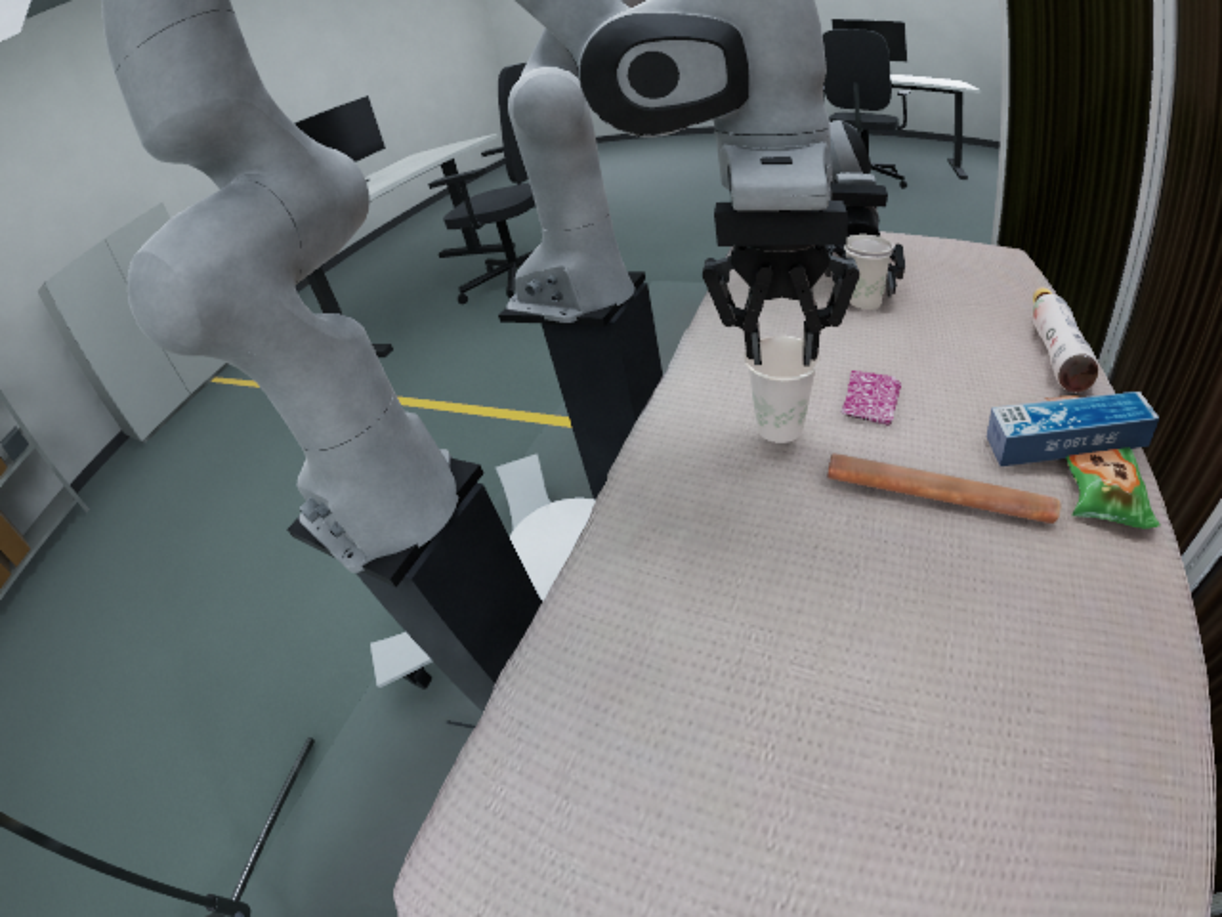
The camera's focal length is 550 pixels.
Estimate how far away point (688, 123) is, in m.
0.316
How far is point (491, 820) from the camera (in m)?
0.331
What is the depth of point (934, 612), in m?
0.383
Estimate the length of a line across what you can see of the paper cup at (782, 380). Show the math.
Real span ≈ 10.6 cm
Edges: (782, 336), (782, 442)
Span in the image = 442 - 336 = 106 px
